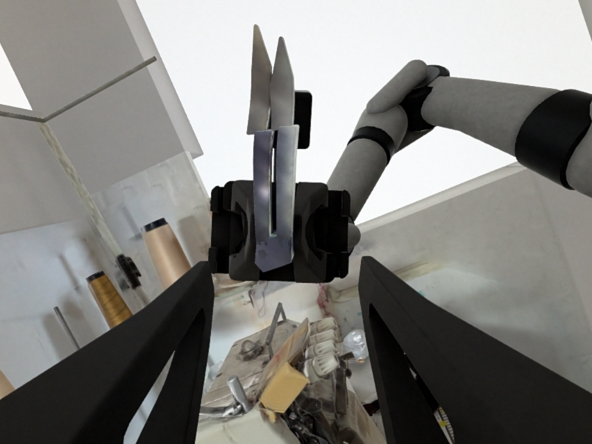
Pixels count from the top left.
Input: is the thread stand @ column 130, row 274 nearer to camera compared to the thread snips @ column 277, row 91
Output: no
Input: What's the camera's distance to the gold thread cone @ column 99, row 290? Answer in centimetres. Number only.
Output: 63.2
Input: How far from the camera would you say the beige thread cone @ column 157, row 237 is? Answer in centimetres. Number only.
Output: 68.3
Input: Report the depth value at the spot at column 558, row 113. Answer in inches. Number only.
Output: 14.1
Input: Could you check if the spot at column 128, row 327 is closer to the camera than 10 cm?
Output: yes
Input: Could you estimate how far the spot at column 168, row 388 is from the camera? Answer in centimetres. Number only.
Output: 9.2
